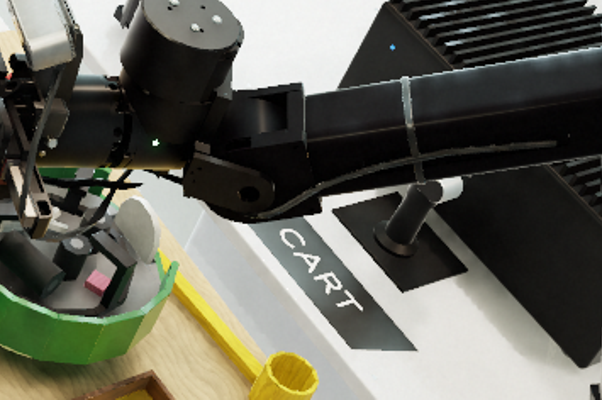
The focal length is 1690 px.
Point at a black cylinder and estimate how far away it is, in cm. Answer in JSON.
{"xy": [26, 268], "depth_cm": 109.5}
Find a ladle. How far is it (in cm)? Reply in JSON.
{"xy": [302, 375], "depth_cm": 116.7}
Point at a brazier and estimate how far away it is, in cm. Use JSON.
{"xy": [63, 333], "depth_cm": 106.9}
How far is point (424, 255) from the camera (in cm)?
146.9
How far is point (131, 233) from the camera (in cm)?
117.5
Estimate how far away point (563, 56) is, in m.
1.01
